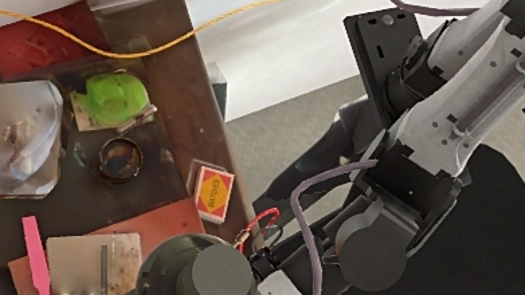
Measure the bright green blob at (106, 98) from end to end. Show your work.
True size ≈ 6.8 cm
Opposite edges: (80, 106), (143, 88)
Size in pixels = sqrt((143 - 80)^2 + (106 - 88)^2) = 66 px
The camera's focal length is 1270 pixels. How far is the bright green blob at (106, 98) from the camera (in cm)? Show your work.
Depth = focal length * true size / size in pixels = 1270 * 6.8 / 66 = 130.8 cm
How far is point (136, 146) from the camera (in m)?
1.241
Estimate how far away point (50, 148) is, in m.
1.210
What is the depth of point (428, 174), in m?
1.109
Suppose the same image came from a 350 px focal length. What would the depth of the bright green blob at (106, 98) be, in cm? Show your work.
Depth = focal length * true size / size in pixels = 350 * 6.8 / 66 = 36.1 cm
